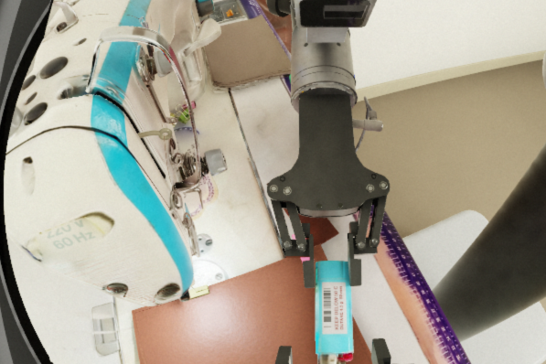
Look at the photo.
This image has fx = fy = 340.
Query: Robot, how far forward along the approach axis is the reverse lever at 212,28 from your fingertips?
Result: 234 millimeters
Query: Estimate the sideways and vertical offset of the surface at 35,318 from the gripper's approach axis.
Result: left 318 millimeters; down 58 millimeters
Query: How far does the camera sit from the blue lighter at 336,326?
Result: 216 millimeters
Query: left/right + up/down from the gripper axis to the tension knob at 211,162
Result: left 75 millimeters; up 110 millimeters
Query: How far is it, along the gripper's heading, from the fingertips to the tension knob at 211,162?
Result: 40 millimeters
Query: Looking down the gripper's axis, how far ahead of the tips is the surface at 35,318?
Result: 62 millimeters
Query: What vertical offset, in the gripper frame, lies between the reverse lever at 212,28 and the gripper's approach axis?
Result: up 258 millimeters
